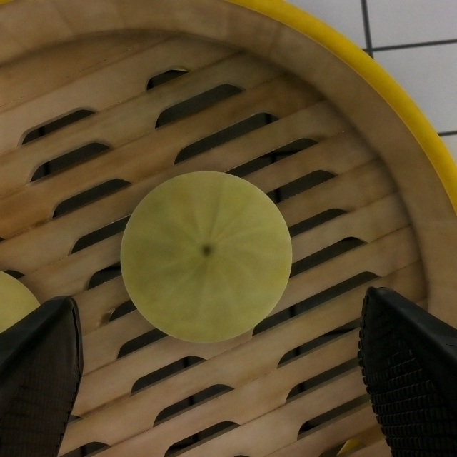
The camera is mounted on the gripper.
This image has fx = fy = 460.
Using the gripper's own axes, the move from the fingertips to the yellow steamed bun at column 206, row 273 is 0.4cm left, 0.6cm up and 1.5cm forward.
The straight-line distance between the gripper tips and the surface at column 166, row 160 is 7.3cm.
Reaching the surface at column 271, row 378 means the fingers travel 2.0cm right, 4.9cm down and 3.6cm forward.
From the end effector fingertips to the surface at column 58, row 249 it is 7.8cm.
